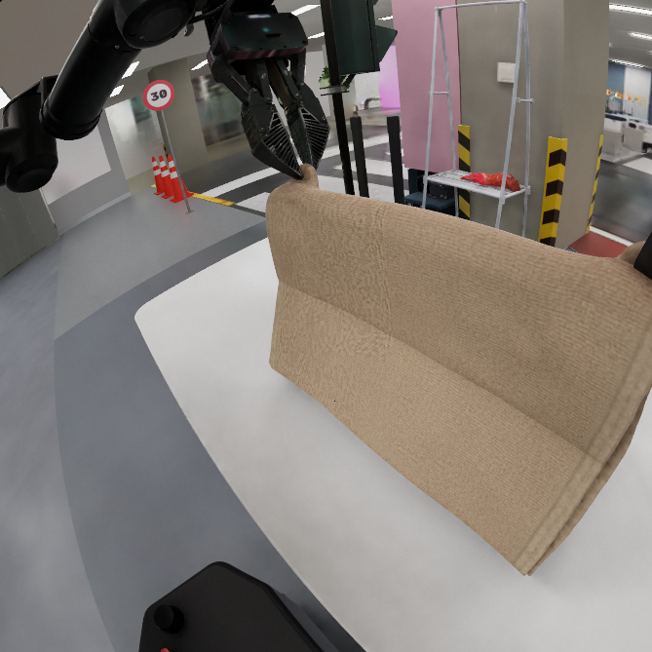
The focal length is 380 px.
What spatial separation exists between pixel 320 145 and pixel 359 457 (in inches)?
11.54

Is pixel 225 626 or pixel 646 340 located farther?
pixel 225 626

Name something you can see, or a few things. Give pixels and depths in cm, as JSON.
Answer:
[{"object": "rack", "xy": [501, 195], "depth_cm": 175.1}, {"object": "beige towel", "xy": [443, 367], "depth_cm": 24.0}]

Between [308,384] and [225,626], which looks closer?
[308,384]

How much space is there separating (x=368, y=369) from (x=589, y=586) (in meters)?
0.254

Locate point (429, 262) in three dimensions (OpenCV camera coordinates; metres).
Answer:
(0.058, -0.037, 0.209)

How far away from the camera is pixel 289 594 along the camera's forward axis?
0.884 metres

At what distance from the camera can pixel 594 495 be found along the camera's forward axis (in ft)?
0.501

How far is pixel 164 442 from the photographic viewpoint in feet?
4.819

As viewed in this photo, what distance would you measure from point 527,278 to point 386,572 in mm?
237

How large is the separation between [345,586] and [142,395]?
1793mm

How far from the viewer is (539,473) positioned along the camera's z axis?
18.1 cm

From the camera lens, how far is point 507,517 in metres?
0.197

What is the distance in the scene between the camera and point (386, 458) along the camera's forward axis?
0.289m

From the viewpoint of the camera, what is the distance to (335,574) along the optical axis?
0.252 metres

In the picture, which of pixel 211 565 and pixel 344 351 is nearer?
pixel 344 351

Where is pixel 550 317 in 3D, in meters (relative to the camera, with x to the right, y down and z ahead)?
(0.104, -0.007, 0.155)

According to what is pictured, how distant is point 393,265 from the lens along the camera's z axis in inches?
9.34
